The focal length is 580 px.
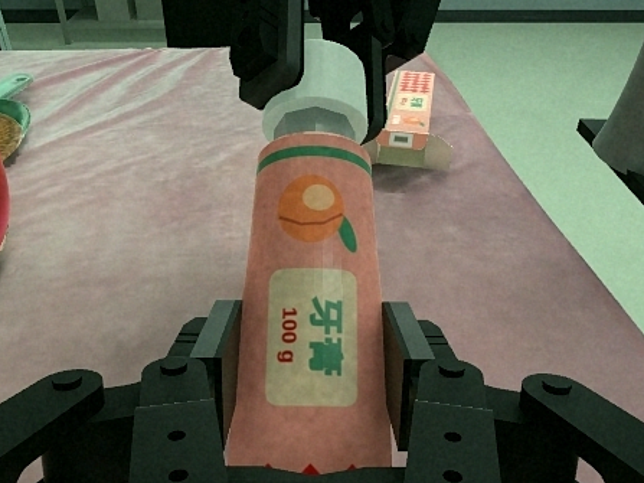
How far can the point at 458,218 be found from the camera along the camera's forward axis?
489 mm

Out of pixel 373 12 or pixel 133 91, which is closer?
pixel 373 12

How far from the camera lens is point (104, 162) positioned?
562mm

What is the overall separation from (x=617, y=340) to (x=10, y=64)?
814 millimetres

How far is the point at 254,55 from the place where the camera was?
6.50 inches

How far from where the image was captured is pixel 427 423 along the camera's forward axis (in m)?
0.09

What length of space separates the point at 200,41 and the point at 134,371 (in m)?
1.29

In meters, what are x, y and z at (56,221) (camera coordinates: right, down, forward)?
(-0.217, -0.016, 0.473)

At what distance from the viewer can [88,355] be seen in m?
0.35

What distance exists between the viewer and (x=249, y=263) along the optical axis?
0.15 metres

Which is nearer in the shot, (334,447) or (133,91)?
(334,447)

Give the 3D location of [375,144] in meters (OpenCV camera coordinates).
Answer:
(0.051, -0.093, 0.557)

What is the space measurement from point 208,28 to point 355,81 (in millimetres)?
1405

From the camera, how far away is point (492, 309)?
39.2 centimetres

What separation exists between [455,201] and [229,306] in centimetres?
39.7

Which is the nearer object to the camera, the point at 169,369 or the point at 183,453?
the point at 183,453

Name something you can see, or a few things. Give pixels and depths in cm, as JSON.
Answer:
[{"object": "toothpaste tube cap", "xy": [329, 88], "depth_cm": 16.6}]

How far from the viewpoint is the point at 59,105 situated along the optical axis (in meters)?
0.68
